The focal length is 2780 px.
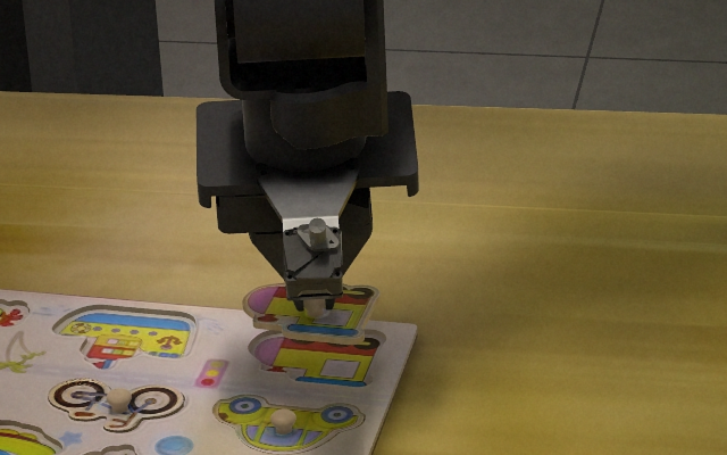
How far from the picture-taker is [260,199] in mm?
1278

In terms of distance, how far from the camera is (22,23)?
1.88 m

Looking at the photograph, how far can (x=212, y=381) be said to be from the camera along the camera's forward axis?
1364 millimetres

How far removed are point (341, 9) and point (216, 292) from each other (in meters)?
0.28

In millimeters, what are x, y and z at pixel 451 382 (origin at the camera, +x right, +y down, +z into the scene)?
(43, 76, 1364)

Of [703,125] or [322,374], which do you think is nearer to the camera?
[322,374]

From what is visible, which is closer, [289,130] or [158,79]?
[289,130]

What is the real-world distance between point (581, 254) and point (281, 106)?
28.3 centimetres

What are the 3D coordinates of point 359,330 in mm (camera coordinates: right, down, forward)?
(-2, 50, 1346)

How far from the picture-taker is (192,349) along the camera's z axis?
1.39m

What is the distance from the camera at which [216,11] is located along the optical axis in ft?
4.03

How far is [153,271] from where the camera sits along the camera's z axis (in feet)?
4.84

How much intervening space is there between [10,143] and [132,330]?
242 millimetres

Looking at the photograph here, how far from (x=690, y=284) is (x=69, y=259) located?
1.086 feet

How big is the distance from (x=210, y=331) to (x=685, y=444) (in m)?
0.26

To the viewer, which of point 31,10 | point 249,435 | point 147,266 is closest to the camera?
point 249,435

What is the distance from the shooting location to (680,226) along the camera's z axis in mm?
1494

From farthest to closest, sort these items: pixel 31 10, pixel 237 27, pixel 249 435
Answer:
pixel 31 10 > pixel 249 435 > pixel 237 27

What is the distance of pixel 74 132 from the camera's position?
1.63m

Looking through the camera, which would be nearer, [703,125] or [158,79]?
[703,125]

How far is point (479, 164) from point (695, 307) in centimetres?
20.0

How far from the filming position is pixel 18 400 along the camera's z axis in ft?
4.45

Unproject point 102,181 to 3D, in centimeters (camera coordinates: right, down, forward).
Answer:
(-14.7, -2.6, 157.2)
